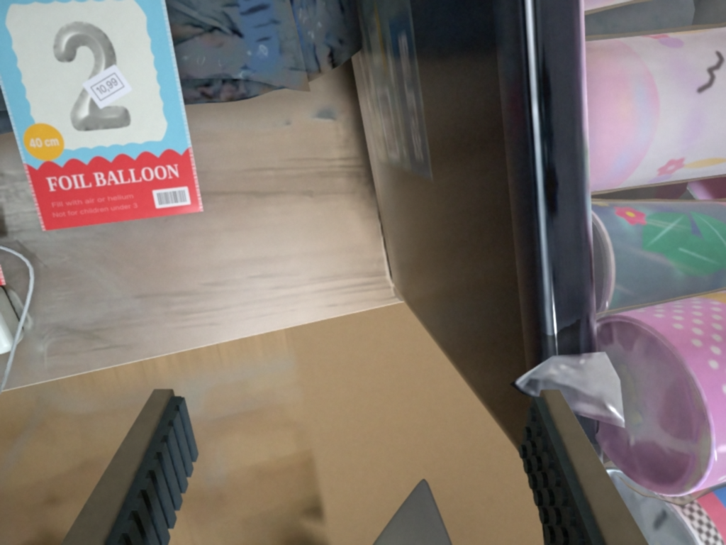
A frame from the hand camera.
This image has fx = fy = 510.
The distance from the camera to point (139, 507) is 9.0 cm.
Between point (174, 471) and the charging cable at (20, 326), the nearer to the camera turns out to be point (174, 471).
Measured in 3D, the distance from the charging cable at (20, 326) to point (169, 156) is 21.5 cm.
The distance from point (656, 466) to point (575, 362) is 5.1 cm.
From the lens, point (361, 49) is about 44.6 cm away.
